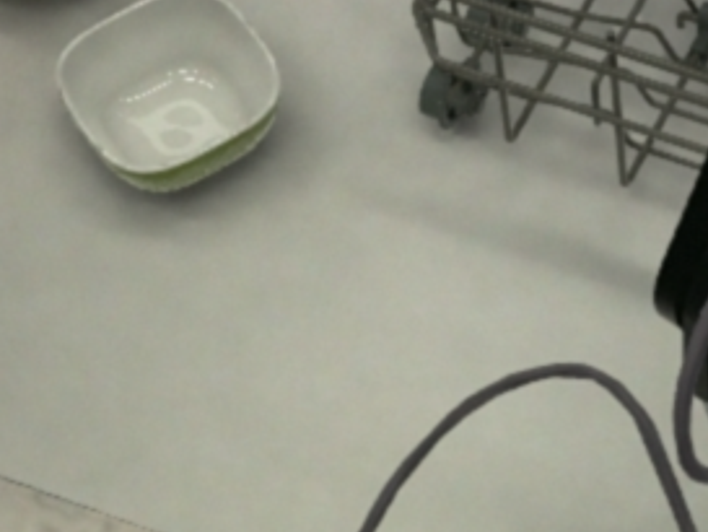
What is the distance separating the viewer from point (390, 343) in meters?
1.884

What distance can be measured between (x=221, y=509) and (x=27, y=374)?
0.128 m

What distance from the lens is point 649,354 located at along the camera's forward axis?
6.116ft

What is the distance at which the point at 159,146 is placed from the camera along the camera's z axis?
1960 mm

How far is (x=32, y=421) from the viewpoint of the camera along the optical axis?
74.03 inches

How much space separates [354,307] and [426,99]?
4.52 inches

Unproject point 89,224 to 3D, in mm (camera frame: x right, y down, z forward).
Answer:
(-133, -21, 1943)

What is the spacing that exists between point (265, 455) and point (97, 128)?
0.675 feet

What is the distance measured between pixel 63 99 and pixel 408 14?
0.191m

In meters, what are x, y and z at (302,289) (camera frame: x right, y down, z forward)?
(-0.026, 0.011, 1.907)

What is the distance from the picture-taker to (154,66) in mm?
1978

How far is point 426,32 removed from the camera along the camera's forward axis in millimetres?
1865

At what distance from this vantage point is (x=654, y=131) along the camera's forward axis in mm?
1817

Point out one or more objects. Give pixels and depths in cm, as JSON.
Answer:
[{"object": "grey dish rack", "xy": [488, 3], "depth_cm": 179.4}, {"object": "white square bowl", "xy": [143, 73], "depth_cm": 197.7}]

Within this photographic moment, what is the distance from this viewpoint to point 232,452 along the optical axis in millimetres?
1858
